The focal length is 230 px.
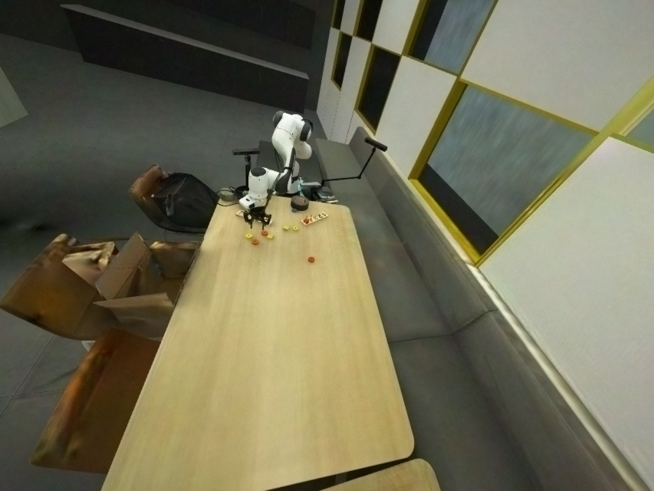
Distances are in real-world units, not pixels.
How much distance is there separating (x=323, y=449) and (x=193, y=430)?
1.344ft

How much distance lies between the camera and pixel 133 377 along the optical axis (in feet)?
3.21

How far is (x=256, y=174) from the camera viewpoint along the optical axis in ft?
3.60

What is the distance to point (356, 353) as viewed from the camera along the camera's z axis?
100.3cm

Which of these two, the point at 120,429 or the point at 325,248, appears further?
the point at 325,248

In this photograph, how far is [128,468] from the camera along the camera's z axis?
0.67 m

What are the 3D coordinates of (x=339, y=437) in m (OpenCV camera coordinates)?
(0.046, 0.658, 0.786)

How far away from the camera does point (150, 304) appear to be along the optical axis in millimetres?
965

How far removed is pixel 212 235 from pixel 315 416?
101.9cm

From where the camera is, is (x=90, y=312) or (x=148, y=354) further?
(x=90, y=312)

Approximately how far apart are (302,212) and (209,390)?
44.31 inches

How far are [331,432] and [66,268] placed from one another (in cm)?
133.6

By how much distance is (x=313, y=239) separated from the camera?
1475mm

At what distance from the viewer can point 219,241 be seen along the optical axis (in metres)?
1.31

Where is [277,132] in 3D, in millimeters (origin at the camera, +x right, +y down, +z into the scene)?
(-245, -584, 1219)

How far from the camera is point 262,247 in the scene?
1.34 m

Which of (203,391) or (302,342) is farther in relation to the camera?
(302,342)
